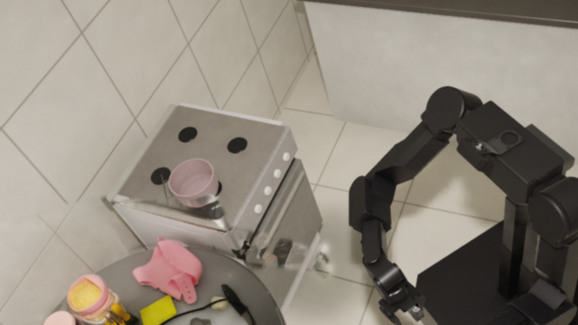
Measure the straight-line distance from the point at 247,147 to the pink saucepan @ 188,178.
0.24 m.

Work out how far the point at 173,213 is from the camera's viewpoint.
2.15 m.

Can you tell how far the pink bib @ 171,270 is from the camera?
2.16 m.

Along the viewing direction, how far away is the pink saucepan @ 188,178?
2.19 m.

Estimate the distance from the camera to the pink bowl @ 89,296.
2.01 m.

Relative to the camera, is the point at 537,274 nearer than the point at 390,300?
No.

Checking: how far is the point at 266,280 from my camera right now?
2.39 m.

